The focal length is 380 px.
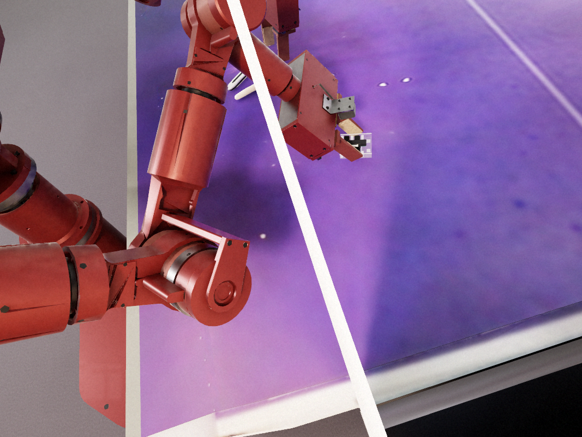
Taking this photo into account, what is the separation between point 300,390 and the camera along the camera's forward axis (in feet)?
1.591

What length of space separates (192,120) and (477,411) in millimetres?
1127

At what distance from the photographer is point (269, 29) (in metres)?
0.804

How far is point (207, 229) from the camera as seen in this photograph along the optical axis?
0.369 metres

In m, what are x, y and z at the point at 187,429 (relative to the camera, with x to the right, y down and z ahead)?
(-0.129, 0.263, 0.488)

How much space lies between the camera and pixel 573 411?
1.023 m

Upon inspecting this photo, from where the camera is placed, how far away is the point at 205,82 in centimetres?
41.1

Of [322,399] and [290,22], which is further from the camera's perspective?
[290,22]

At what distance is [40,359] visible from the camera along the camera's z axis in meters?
1.419

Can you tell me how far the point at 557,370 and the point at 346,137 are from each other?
3.231 feet

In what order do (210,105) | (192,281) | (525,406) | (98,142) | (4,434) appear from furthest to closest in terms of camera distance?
1. (98,142)
2. (4,434)
3. (525,406)
4. (210,105)
5. (192,281)

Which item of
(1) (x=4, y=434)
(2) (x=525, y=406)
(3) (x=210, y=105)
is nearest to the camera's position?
(3) (x=210, y=105)

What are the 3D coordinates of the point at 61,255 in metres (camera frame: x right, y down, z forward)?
(-0.176, 0.029, 0.306)

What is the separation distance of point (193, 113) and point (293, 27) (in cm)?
40.4

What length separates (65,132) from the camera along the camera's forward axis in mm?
2073

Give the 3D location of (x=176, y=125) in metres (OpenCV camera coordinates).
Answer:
(-0.119, -0.097, 0.406)

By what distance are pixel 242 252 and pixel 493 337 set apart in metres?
0.344

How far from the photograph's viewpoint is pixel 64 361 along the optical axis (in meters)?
1.397

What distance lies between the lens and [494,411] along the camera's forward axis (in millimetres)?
1061

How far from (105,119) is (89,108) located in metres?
0.159

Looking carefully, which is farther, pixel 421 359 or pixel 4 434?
pixel 4 434

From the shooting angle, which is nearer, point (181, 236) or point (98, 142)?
point (181, 236)

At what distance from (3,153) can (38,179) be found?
0.074m
